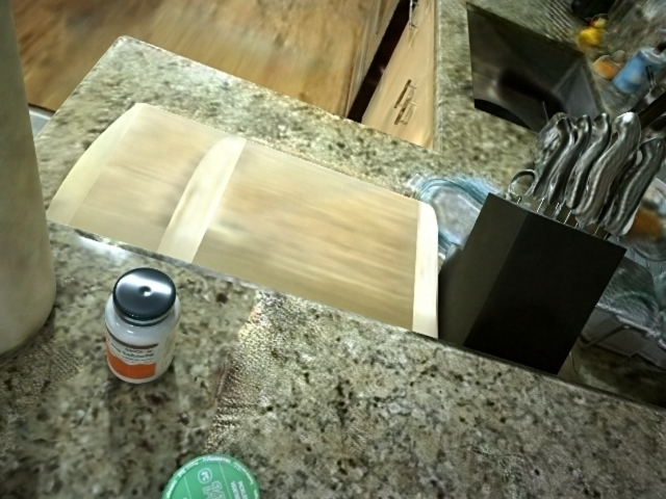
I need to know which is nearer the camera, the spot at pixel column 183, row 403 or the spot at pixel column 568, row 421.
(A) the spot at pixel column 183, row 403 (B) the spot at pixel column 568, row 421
(A) the spot at pixel column 183, row 403

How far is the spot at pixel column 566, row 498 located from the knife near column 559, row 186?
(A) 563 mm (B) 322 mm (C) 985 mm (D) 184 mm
(B) 322 mm

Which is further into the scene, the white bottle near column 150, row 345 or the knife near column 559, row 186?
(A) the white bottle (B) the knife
(B) the knife

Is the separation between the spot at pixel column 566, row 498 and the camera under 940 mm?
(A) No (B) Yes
(B) Yes

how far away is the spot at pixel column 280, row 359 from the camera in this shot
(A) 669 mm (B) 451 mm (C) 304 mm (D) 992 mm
(B) 451 mm

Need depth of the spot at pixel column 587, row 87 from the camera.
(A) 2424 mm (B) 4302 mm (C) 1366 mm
(C) 1366 mm

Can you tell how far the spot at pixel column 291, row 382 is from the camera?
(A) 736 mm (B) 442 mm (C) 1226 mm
(B) 442 mm

